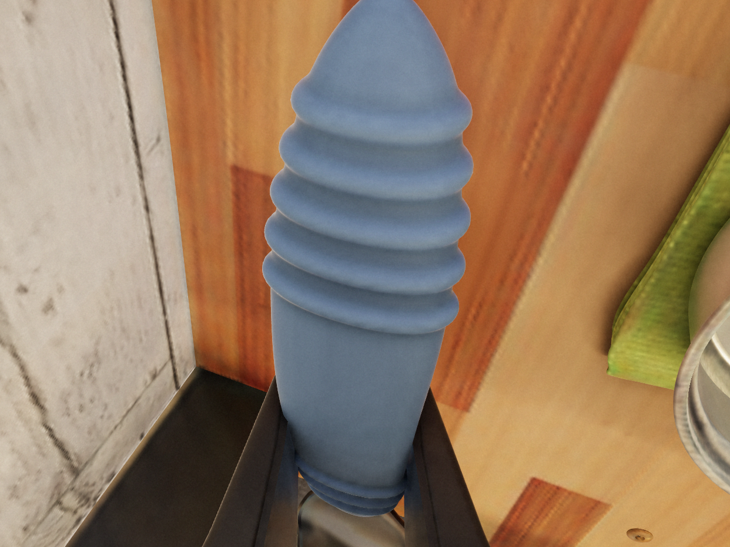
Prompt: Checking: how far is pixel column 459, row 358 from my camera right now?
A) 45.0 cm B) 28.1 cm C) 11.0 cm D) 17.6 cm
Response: D) 17.6 cm

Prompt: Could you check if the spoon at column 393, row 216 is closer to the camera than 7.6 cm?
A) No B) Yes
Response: B) Yes

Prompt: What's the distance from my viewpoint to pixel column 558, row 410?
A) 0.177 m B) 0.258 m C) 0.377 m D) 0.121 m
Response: A) 0.177 m

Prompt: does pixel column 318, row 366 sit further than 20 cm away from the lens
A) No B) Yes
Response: A) No

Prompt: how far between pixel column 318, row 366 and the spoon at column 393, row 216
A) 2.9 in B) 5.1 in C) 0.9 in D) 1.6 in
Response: C) 0.9 in

